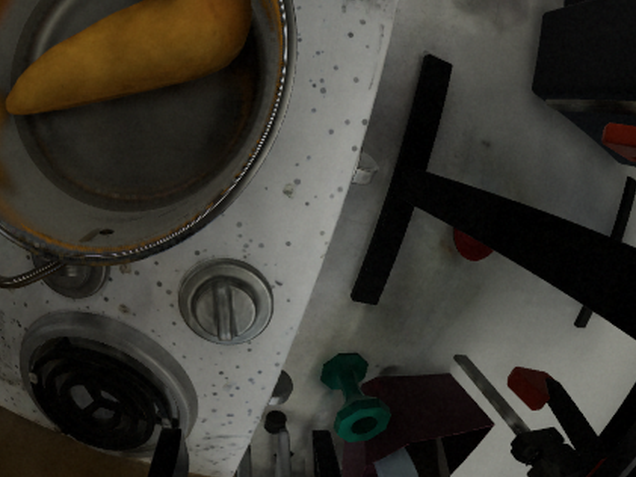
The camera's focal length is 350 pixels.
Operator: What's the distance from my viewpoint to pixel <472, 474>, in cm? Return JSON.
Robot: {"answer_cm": 136.9}
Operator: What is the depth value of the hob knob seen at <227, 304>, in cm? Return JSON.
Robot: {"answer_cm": 17.0}
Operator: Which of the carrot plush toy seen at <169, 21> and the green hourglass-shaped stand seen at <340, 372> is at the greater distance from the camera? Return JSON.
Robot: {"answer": "green hourglass-shaped stand"}
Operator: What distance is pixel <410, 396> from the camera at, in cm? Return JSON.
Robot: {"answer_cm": 90.1}
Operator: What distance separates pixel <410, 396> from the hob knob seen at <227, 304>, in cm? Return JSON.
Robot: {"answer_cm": 89.3}
